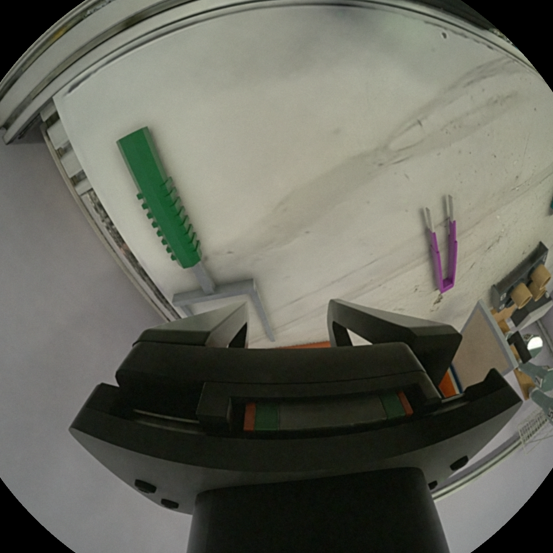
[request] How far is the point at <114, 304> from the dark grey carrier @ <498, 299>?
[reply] 58.4 centimeters or so.
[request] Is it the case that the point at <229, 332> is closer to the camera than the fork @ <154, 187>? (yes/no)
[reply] Yes.
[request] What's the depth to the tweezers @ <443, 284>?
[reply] Roughly 24.5 centimeters.
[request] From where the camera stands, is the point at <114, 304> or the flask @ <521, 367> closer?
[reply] Going with the point at <114, 304>.
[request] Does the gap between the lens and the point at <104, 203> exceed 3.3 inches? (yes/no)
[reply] Yes.
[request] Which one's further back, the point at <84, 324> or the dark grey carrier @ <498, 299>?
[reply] The dark grey carrier @ <498, 299> sits farther back.
